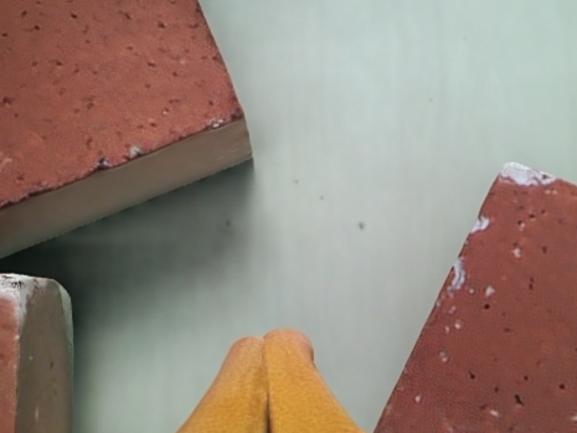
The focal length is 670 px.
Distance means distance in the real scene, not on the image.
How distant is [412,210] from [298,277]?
45 mm

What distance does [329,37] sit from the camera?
0.772ft

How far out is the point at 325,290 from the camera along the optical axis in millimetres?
221

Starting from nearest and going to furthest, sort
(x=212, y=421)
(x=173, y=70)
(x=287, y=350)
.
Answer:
1. (x=212, y=421)
2. (x=287, y=350)
3. (x=173, y=70)

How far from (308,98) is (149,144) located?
0.07m

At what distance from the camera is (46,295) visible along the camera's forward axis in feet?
0.62

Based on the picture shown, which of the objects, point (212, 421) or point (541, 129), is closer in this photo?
point (212, 421)

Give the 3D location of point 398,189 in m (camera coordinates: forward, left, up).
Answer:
(0.227, -0.038, 0.009)

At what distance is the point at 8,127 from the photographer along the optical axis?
176mm

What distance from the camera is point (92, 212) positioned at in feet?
0.69

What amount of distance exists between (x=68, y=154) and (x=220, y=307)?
0.07m

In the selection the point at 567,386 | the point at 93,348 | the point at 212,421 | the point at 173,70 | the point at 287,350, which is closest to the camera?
the point at 212,421

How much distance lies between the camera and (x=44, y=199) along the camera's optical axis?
0.585 feet

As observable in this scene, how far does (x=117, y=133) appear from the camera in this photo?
0.18m

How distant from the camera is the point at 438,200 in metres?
0.23

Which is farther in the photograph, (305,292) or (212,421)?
(305,292)

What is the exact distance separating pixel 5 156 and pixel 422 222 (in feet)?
0.43

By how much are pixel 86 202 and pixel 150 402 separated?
0.07 metres

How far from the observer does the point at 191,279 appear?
22.1 centimetres

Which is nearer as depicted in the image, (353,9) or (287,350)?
(287,350)

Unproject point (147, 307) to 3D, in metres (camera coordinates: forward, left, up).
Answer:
(0.219, 0.046, -0.030)

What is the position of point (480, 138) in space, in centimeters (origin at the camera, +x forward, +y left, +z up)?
(23.1, -6.7, 2.7)

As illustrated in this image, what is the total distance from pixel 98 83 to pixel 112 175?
0.082 ft
